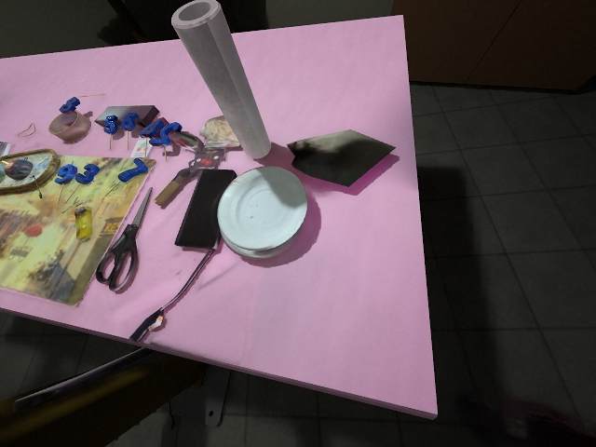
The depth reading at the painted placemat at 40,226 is 40 cm.
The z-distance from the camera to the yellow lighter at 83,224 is 38 cm.
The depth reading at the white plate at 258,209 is 32 cm.
